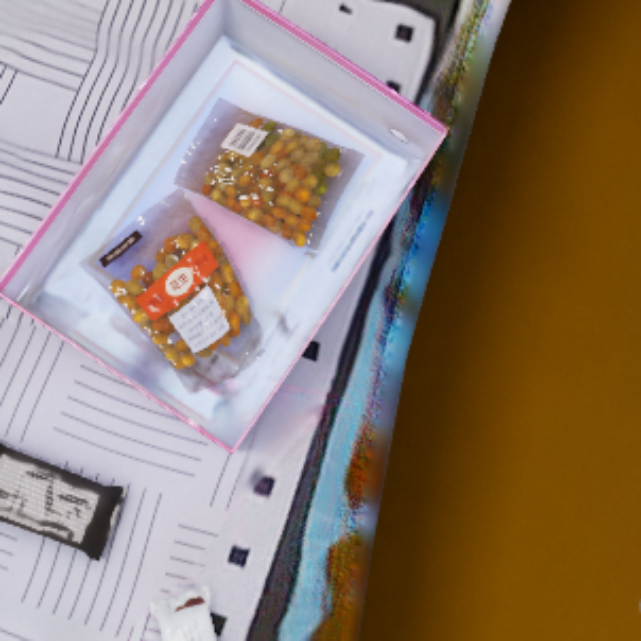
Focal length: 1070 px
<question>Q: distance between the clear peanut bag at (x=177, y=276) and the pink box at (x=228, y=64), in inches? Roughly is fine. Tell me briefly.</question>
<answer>Somewhere around 7 inches.</answer>
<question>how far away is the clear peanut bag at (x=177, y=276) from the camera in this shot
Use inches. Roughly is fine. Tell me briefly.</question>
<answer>Somewhere near 33 inches.</answer>
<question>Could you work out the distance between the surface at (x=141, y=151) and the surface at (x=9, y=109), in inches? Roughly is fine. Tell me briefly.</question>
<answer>Straight line: 5 inches.</answer>
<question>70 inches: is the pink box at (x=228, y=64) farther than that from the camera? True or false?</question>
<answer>False</answer>
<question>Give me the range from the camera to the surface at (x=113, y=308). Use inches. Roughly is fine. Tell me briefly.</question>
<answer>Estimated at 33 inches.</answer>
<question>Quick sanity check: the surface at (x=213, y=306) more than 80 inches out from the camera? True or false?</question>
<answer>False</answer>
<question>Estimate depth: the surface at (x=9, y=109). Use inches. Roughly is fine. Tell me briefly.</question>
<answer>About 34 inches.</answer>
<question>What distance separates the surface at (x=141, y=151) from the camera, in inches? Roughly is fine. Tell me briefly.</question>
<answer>34 inches, roughly.</answer>
